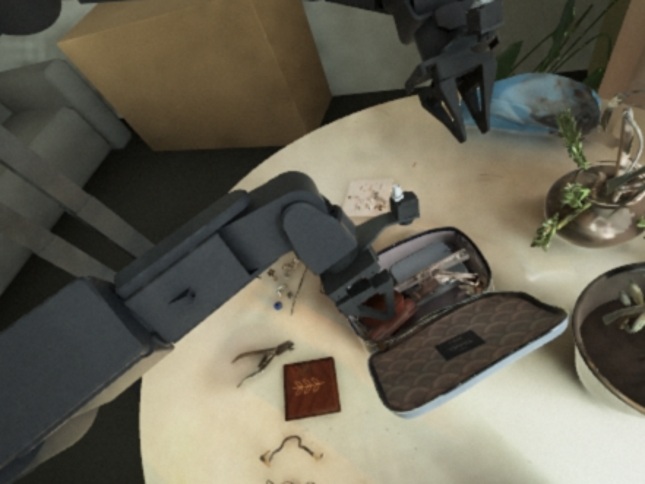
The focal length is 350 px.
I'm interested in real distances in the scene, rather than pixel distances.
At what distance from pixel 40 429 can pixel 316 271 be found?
25.7 centimetres

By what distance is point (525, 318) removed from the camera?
13.78 inches

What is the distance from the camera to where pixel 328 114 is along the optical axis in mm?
2003

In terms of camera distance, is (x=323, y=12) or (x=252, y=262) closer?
(x=252, y=262)

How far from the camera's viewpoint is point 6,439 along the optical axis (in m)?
0.24

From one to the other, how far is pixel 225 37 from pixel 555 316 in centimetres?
162.7

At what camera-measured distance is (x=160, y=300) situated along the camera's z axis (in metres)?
0.31

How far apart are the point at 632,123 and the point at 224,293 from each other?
0.42m

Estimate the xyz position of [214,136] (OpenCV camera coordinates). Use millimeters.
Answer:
(-634, -601, 2076)

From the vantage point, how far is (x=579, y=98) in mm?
565

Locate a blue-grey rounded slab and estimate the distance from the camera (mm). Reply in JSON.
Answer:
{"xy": [433, 255], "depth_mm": 502}

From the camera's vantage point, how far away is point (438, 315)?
41.6 centimetres

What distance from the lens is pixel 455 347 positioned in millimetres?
355

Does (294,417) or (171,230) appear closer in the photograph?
(294,417)

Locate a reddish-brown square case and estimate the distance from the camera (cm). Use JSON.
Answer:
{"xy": [303, 382], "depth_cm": 46.4}

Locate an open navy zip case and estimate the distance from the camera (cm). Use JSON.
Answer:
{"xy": [471, 353], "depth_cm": 33.6}

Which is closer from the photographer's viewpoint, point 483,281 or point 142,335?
point 142,335

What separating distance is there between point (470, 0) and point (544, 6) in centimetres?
139.5

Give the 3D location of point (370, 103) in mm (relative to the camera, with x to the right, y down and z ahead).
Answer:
(255, -735, 1940)

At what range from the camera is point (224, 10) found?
56.13 inches
